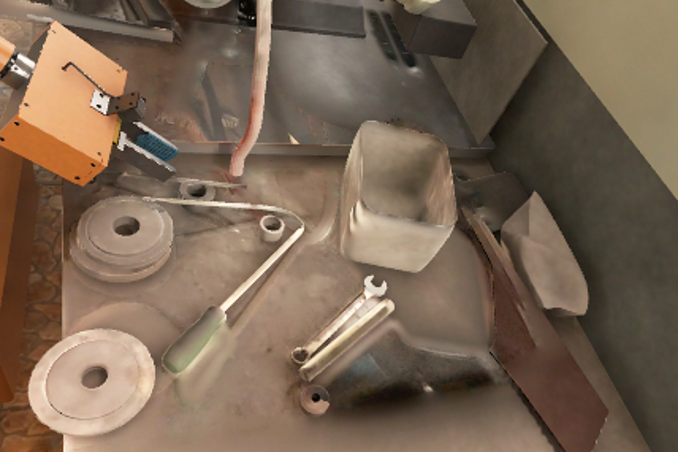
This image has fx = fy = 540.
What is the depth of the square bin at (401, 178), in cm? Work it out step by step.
True size ~ 19.7 cm
Opposite edges: (386, 267), (413, 130)
Size in the image = sqrt((413 - 386)**2 + (267 - 130)**2) = 140 px
Depth = focal length * true size / size in the image = 540 * 19.7 / 140 = 76.0 cm
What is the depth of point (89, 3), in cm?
84.3
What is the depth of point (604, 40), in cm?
72.6
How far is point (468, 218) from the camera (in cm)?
83.5
